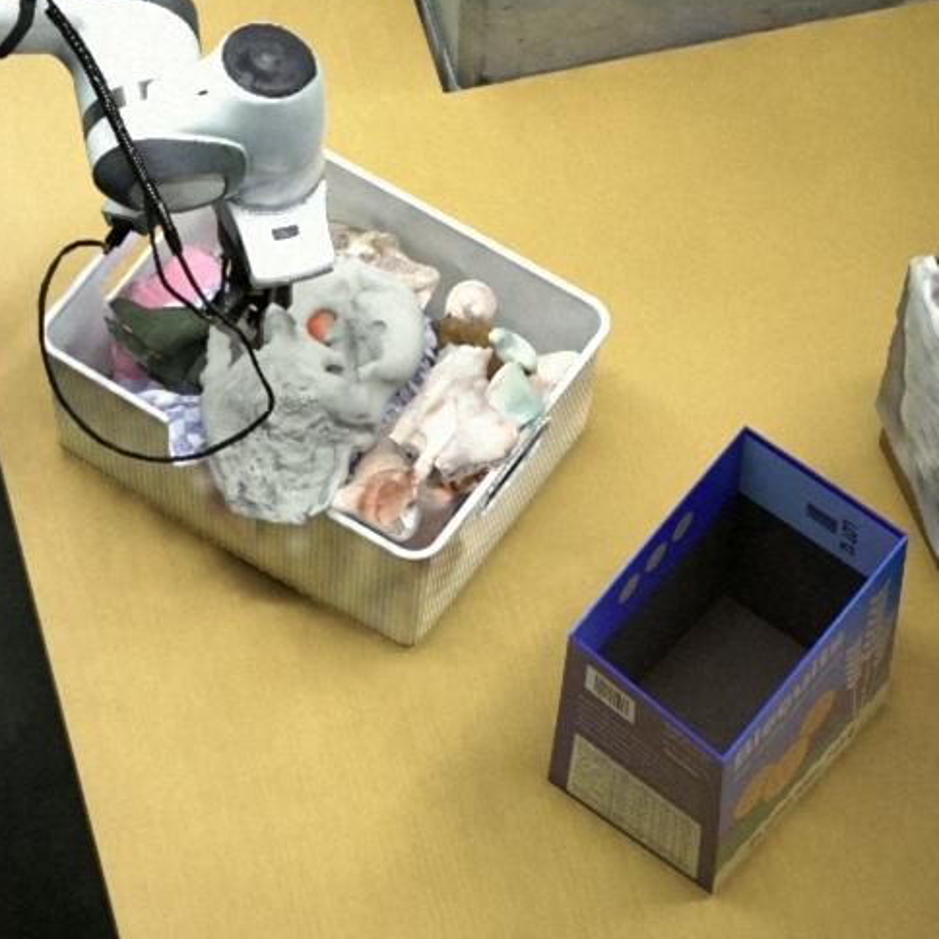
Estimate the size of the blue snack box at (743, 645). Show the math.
Real size ~ 33.0 cm
Endpoints: (599, 817), (864, 504)
Size in the image = sqrt((864 - 599)**2 + (817 - 504)**2) = 410 px
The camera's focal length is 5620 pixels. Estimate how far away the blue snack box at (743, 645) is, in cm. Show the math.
Depth = focal length * real size / size in the image = 5620 * 33.0 / 410 = 452.3 cm
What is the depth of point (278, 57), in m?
4.062
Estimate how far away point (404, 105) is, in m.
4.844
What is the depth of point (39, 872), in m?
5.286
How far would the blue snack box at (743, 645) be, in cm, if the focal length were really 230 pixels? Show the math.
Depth = focal length * real size / size in the image = 230 * 33.0 / 410 = 18.5 cm
